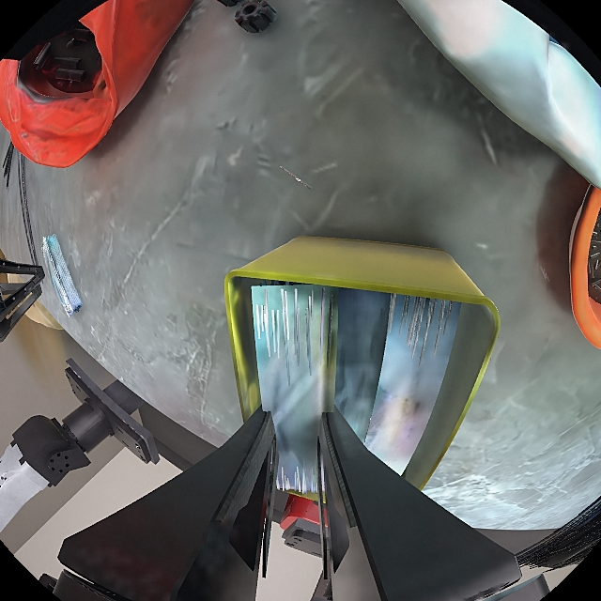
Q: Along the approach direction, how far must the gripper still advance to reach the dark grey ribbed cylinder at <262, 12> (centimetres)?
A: Depth-wise, along the approach, the dark grey ribbed cylinder at <262, 12> lies in front of the fingers by 4.5 cm.
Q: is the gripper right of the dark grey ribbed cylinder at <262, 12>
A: yes
